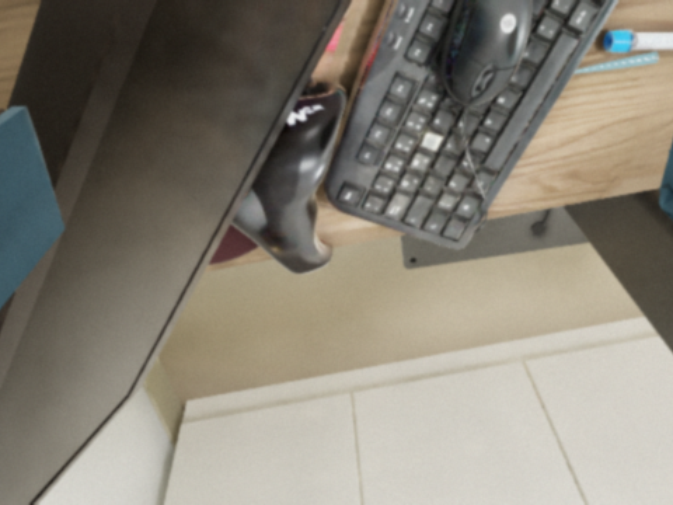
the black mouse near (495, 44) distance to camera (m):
0.41
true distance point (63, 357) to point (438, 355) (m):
1.46
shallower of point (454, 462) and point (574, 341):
point (454, 462)
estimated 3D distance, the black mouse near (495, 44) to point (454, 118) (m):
0.08
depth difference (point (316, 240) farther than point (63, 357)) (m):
0.25
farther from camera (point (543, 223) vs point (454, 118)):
point (543, 223)
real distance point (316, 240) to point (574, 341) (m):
1.29
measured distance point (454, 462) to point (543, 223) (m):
0.58
